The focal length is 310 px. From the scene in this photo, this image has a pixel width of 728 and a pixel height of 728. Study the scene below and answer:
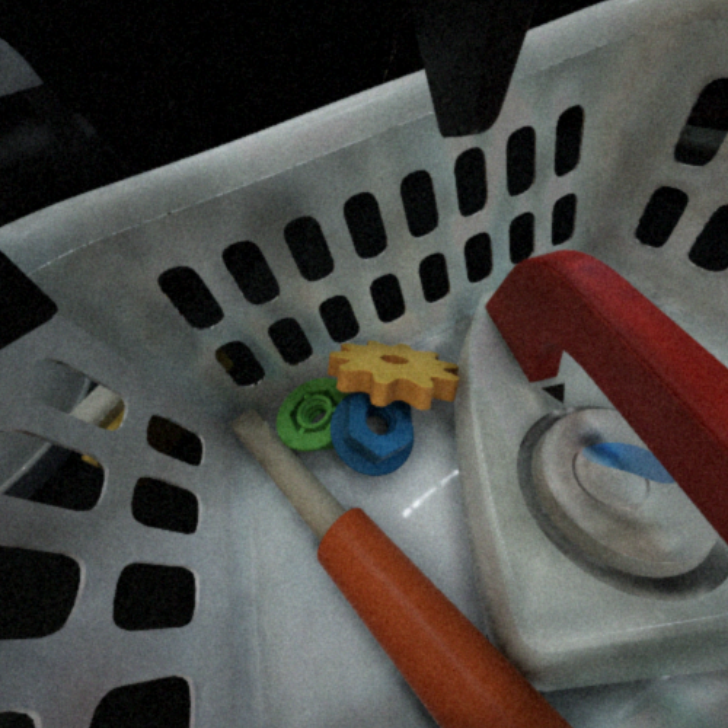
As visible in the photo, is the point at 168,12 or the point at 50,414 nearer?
the point at 50,414

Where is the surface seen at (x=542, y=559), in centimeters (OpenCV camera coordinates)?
(4.4, 4.6, 8.2)

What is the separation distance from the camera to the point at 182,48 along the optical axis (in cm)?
31.6

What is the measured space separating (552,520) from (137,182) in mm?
157

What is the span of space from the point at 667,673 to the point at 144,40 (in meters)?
0.57

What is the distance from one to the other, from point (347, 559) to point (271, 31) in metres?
0.53

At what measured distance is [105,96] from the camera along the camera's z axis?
324 mm

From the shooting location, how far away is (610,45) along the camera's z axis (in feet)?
0.34

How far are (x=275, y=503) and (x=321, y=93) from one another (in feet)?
1.74

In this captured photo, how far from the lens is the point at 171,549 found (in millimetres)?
106

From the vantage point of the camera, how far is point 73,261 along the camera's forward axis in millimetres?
102

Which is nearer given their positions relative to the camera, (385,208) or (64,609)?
(385,208)

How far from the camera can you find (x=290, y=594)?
0.12 metres

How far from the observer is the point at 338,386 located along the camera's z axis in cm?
12.0

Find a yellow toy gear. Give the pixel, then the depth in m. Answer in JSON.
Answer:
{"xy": [376, 360], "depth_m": 0.130}

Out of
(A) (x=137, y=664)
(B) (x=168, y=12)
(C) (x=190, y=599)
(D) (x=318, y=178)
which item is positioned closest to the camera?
(A) (x=137, y=664)

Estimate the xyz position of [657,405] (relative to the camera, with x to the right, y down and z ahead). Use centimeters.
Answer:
(5.0, 0.6, 5.3)

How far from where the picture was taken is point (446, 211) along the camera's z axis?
0.421ft

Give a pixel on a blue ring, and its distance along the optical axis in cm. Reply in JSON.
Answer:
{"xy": [367, 460], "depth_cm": 12.5}
